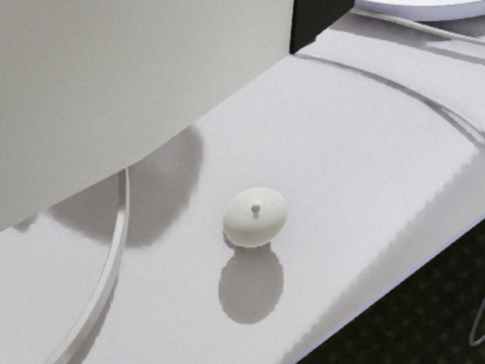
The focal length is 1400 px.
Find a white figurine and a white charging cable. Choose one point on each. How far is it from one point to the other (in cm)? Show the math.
White figurine: at (263, 224), depth ≈ 100.7 cm
White charging cable: at (303, 53), depth ≈ 110.2 cm
Offset in the image plane ≈ 14.8 cm
Depth offset = 110.2 - 100.7 = 9.5 cm
Straight-line distance = √(offset in the image plane² + depth offset²) = √(14.8² + 9.5²) = 17.6 cm
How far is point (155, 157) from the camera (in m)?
1.09
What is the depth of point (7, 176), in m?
0.77
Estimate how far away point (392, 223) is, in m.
1.06
